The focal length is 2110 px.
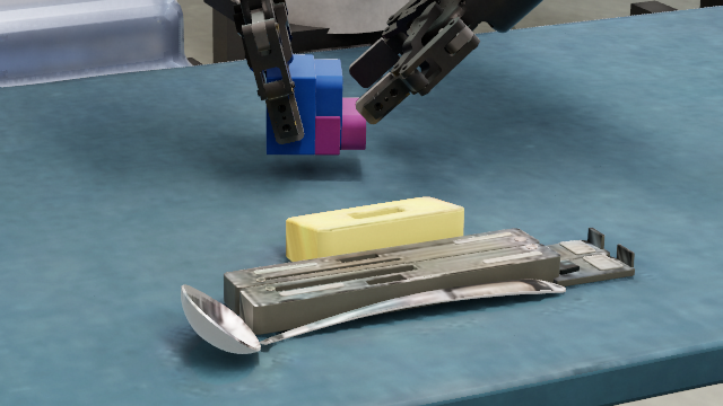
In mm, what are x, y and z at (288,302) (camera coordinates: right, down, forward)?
(-46, 63, 1337)

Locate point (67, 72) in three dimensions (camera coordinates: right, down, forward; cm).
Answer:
(-27.8, -12.3, 199.5)

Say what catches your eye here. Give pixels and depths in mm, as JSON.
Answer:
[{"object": "yellow block", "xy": [371, 221], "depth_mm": 1422}, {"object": "silver metal ladle", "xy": [205, 308], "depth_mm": 1340}]

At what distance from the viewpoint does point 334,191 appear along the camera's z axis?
1.596 m

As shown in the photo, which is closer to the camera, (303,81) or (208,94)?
(303,81)

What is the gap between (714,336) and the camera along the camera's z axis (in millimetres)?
1348

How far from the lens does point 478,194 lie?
1594 millimetres

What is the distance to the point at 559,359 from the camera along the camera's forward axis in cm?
131.1

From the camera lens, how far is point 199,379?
127.5 cm

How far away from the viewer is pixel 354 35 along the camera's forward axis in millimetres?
1982

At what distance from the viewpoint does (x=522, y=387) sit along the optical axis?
1279mm

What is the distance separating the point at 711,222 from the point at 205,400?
0.469 meters

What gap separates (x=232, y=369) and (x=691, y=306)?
0.317m

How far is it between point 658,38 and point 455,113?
1.044ft

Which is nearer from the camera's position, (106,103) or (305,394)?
(305,394)

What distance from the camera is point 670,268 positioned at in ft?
4.780

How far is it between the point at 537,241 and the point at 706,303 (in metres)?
0.123

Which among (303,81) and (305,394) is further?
(303,81)
